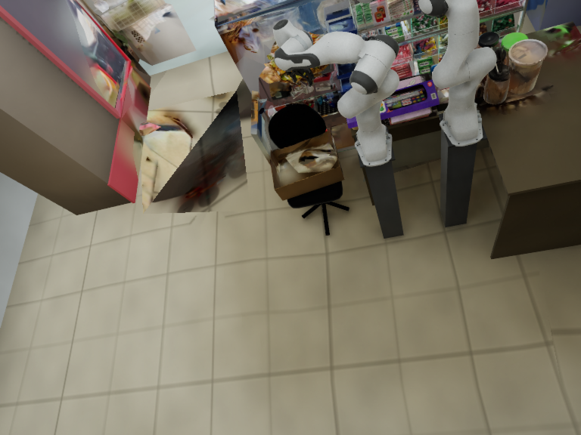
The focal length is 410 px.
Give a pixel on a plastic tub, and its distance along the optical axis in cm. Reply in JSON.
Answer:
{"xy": [522, 77], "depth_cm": 203.7}

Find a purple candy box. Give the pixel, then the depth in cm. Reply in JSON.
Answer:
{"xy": [430, 101], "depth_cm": 214.9}

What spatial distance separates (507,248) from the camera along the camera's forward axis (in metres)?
2.54

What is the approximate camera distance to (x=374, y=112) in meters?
1.87

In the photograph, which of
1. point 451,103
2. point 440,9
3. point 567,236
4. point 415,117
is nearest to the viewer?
point 440,9

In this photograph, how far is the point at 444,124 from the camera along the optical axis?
2007 mm

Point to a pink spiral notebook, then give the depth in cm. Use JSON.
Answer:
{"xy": [409, 115], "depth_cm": 219.1}

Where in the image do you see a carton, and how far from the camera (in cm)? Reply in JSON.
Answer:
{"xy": [290, 178], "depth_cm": 288.4}

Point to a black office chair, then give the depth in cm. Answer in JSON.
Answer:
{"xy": [287, 130], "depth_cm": 272.1}

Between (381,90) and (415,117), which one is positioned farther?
(415,117)

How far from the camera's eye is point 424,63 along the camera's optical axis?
8.056 ft

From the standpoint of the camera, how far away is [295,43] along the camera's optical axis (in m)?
1.68

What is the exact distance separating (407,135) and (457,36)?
1.20 metres

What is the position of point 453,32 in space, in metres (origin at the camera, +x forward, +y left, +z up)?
(1.561, -0.614, 0.697)

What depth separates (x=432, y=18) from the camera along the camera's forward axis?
2155mm

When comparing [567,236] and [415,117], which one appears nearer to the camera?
[415,117]

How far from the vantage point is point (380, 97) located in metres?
1.59

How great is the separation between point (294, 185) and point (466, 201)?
107.0 centimetres

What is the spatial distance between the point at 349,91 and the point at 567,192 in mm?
1167

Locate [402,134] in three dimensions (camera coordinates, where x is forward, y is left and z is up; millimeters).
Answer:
(2735, -736, 547)

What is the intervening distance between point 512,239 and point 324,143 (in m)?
1.32

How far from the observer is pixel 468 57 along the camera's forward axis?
1671 mm
